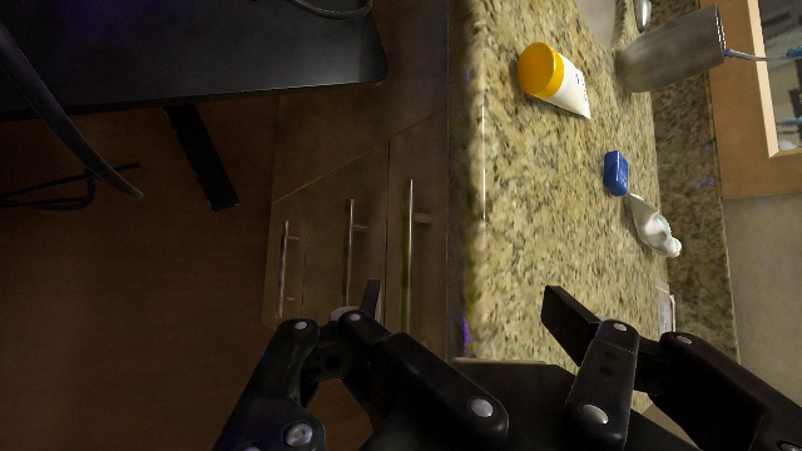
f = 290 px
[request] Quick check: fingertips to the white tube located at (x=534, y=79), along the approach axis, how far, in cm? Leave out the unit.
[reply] 12.7
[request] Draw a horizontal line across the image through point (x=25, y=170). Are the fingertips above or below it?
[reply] below
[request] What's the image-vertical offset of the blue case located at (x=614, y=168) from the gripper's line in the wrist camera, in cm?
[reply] 5.6 up
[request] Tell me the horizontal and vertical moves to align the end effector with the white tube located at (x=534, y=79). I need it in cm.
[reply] 8.2 right, 13.8 up
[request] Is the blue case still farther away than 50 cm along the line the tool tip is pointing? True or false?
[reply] false
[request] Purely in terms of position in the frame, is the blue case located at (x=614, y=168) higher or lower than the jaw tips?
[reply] higher
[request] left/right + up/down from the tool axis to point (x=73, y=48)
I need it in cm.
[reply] 23.3 left, 13.7 up
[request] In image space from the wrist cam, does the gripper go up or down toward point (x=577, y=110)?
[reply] up
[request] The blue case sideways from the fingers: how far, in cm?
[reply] 23.5 right
